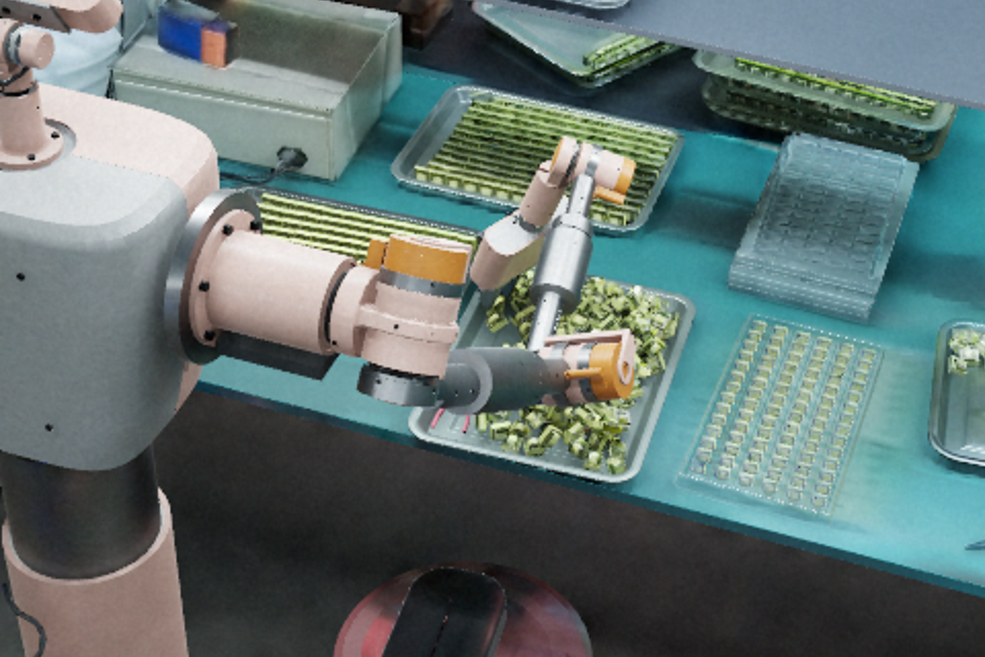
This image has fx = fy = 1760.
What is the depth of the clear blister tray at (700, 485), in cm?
227.1
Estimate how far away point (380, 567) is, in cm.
298.1
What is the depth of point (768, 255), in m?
2.45
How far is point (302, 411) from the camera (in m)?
2.23
